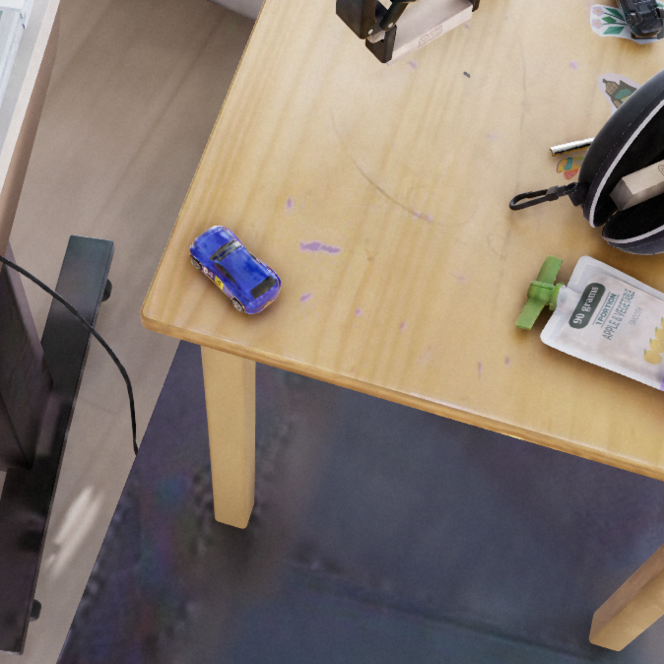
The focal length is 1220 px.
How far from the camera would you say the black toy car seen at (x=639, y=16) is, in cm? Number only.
92.0
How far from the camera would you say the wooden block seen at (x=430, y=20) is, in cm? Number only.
84.6
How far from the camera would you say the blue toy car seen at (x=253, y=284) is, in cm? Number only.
79.3
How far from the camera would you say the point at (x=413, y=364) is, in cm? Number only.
80.2
